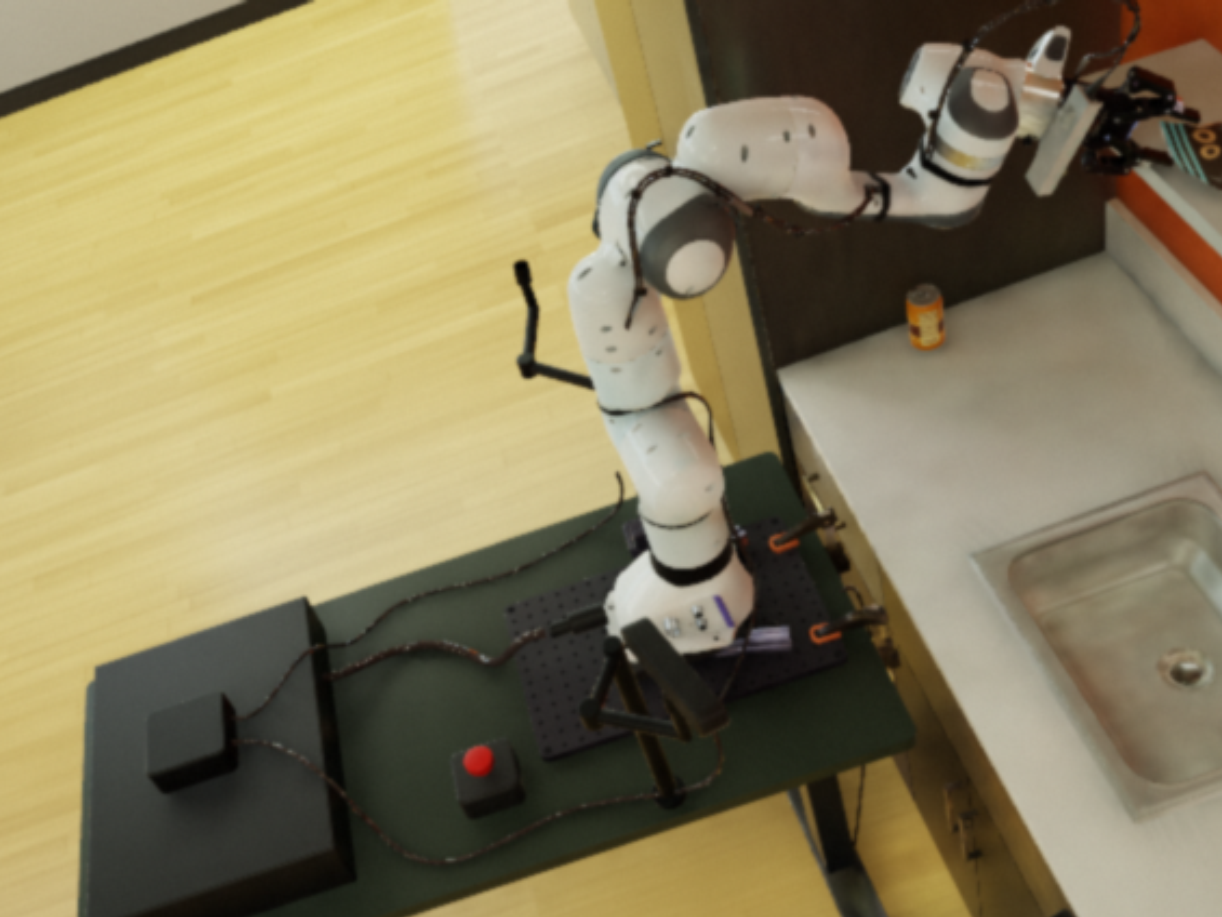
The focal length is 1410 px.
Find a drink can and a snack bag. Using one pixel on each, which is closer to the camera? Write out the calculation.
Drink can: at (924, 319), depth ≈ 232.5 cm
Snack bag: at (1186, 143), depth ≈ 170.1 cm
Depths: 170.1 < 232.5
Answer: snack bag
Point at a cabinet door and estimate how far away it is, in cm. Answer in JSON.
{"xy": [1000, 887], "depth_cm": 213.0}
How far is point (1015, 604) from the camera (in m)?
1.996
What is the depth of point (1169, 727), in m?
1.929
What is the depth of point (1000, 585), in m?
2.025
